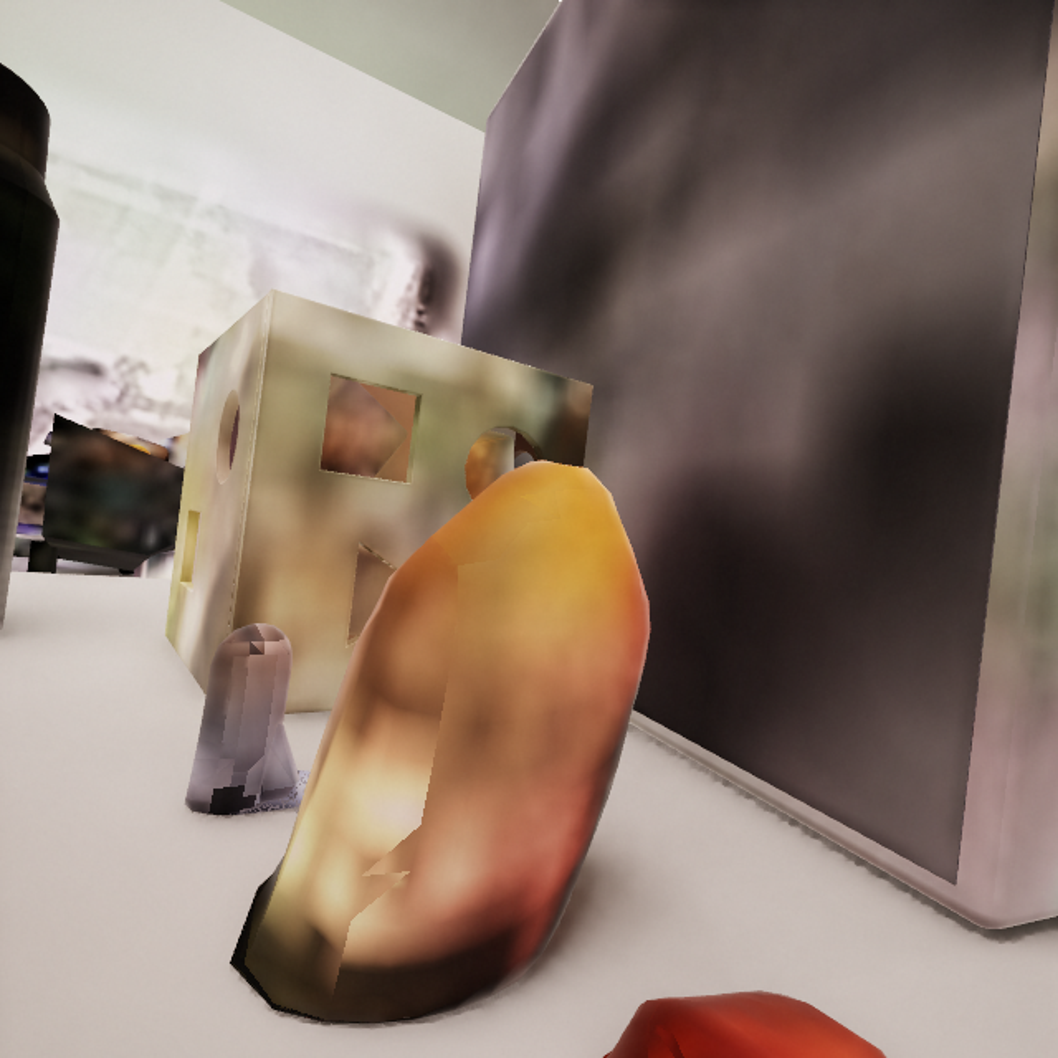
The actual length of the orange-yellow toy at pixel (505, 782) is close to 9.2 cm.
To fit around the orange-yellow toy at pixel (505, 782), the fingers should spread 5.1 cm.
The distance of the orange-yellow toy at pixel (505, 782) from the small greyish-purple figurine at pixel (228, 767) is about 8.1 cm.
